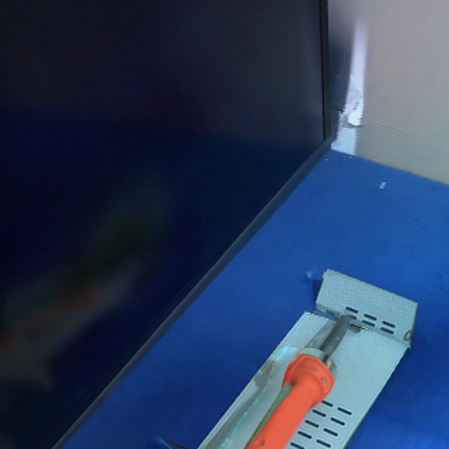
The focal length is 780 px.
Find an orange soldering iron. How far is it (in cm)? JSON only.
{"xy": [274, 429], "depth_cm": 45.7}
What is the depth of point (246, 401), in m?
0.519
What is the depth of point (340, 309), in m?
0.584
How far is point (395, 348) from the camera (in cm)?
55.9
